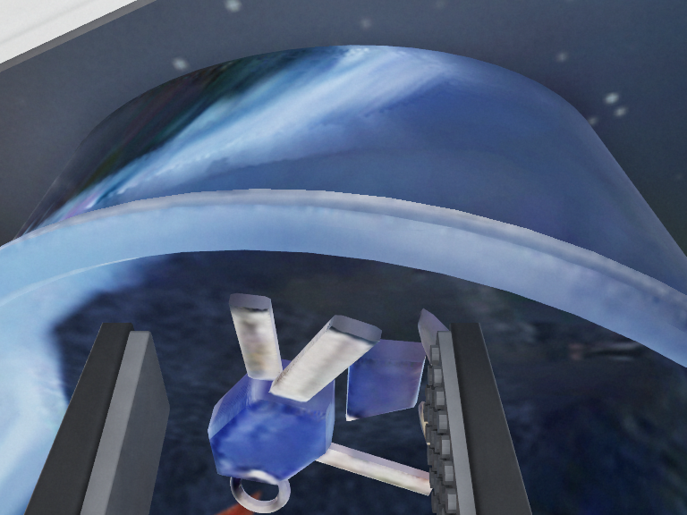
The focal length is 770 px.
Looking through the camera, the keys located at column 242, row 431 are about 16.4 centimeters away.
The actual distance between the keys located at column 242, row 431 and the point at column 659, row 225 is close to 9.3 centimeters.
Weighing the point at column 659, row 225 against the point at column 112, row 480 for camera distance, the nearer is the point at column 112, row 480.
Of the two, the point at column 304, row 114 and the point at column 48, row 398, the farther is the point at column 48, row 398.
The photo places the point at column 350, row 158 at a depth of 12.6 centimeters.
As far as I can tell, the point at column 569, row 324 is 15.9 centimeters from the camera.
Measured in 3D, the distance from the point at column 304, row 114 to the point at column 350, row 158 is 1.8 centimeters.
